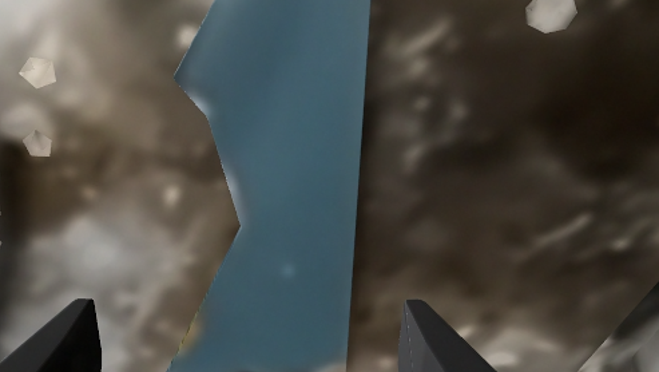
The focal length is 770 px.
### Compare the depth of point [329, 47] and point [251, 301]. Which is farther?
point [251, 301]

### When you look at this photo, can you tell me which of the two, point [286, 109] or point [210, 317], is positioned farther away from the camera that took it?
point [210, 317]

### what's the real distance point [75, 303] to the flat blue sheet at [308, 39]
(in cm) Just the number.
7.1

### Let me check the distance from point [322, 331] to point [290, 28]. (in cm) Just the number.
8.1

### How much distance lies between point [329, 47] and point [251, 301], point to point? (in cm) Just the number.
6.9

